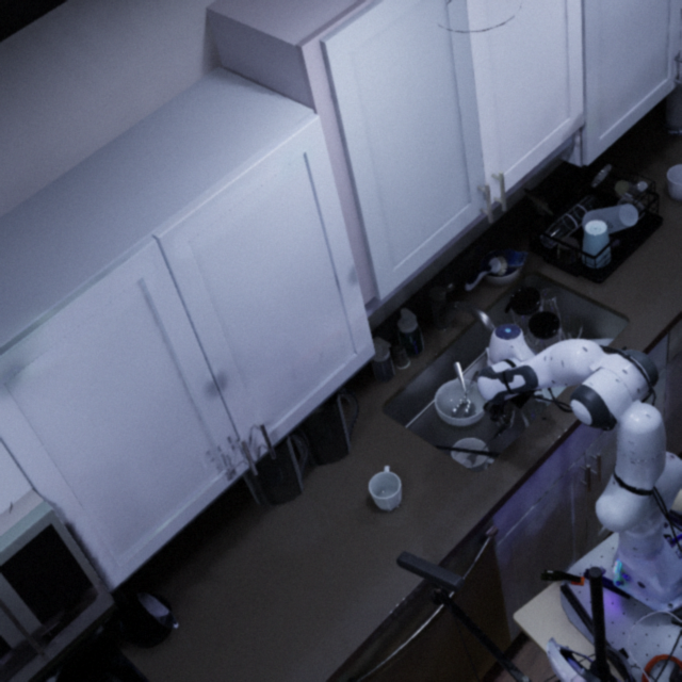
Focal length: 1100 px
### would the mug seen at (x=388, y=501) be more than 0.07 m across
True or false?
true

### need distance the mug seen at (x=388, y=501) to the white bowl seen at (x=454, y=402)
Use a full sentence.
The mug seen at (x=388, y=501) and the white bowl seen at (x=454, y=402) sit about 0.54 m from each other.

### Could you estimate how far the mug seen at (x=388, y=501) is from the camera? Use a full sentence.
By my estimate, the mug seen at (x=388, y=501) is 2.97 m from the camera.

